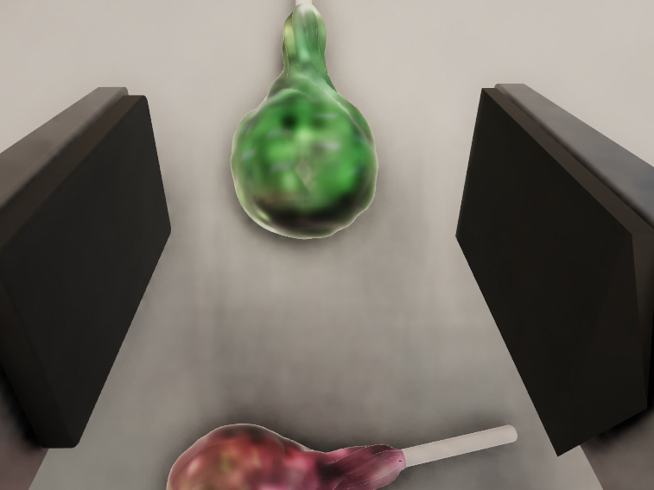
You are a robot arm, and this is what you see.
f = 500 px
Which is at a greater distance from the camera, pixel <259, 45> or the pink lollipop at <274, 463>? pixel <259, 45>
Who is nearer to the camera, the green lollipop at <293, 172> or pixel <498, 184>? pixel <498, 184>
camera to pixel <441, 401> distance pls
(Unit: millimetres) 113
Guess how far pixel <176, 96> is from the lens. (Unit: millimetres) 114
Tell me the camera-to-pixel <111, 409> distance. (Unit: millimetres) 110
